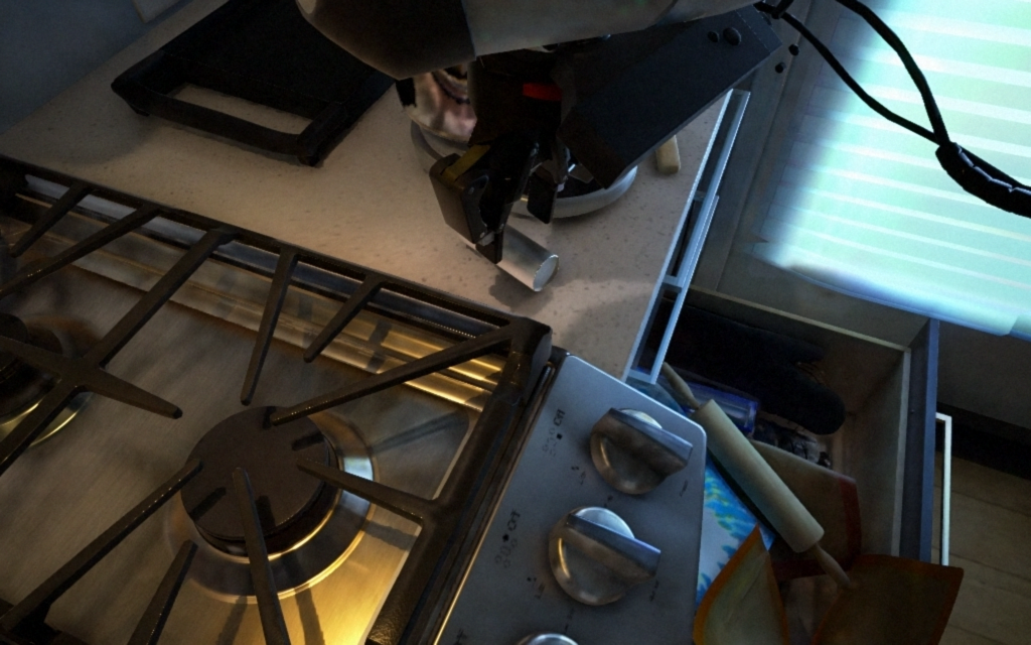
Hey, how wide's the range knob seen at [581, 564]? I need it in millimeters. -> 59
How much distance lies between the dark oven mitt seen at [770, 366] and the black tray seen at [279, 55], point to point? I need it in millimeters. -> 925
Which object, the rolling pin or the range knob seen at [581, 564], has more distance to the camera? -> rolling pin
